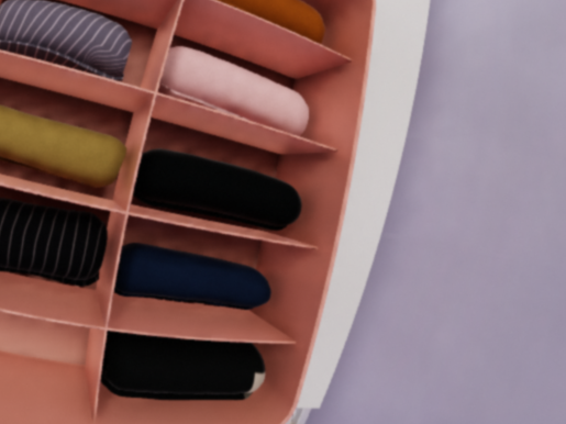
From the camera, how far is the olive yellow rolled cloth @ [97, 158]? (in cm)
18.8 centimeters

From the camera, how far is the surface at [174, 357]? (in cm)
20.4 centimeters

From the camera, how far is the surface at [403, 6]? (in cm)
35.2 centimeters

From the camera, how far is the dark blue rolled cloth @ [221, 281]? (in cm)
23.5 centimeters

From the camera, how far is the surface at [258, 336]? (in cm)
22.9 centimeters

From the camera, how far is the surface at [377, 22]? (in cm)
33.4 centimeters

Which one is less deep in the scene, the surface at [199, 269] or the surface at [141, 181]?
The surface at [141, 181]

